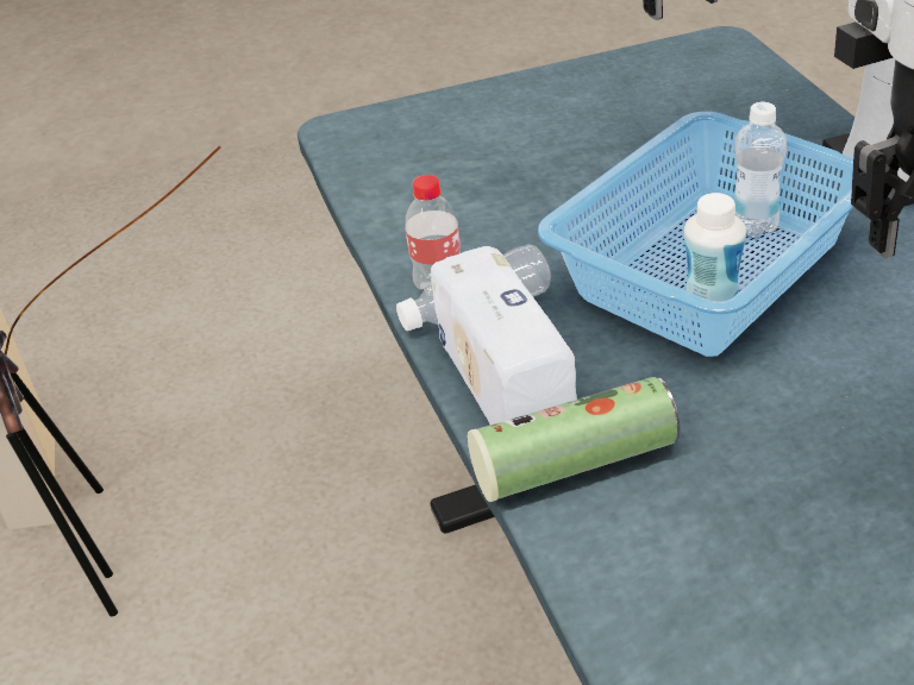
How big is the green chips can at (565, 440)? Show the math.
True size: about 18.7 cm
Edge pixels: (492, 462), (675, 407)
Apparent size = sqrt((675 - 492)^2 + (462 - 407)^2) = 191 px
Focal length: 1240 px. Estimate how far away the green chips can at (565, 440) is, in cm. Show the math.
Depth = focal length * true size / apparent size = 1240 * 18.7 / 191 = 121.4 cm
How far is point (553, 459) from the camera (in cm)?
116.3
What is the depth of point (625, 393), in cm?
120.1
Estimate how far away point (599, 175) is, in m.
1.635
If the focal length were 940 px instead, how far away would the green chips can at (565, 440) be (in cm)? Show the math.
Depth = focal length * true size / apparent size = 940 * 18.7 / 191 = 92.0 cm
